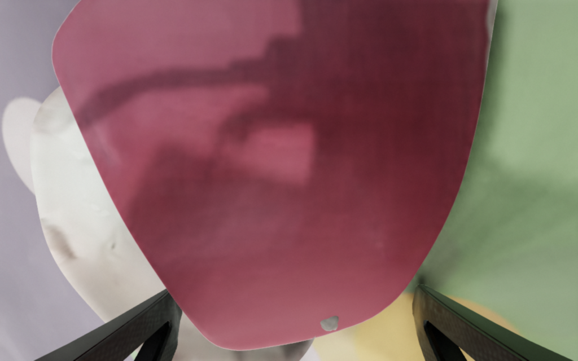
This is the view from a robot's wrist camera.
Can you confirm the spot at pixel (9, 319) lies to the right of the end effector?
no
Operator question: how far should I jog the arm left/right and up/down to center on the spot at pixel (115, 315)?
left: 105 millimeters and down: 42 millimeters
For the next grasp on the spot at pixel (34, 238), shift left or shift right?
left
How far is the spot at pixel (9, 319) displaced vertically from the end effector's aim, in the end effector frame?
down: 128 millimeters
How far is the spot at pixel (9, 319) in front of your fingers, counting only the gripper's forward direction?
98 millimeters
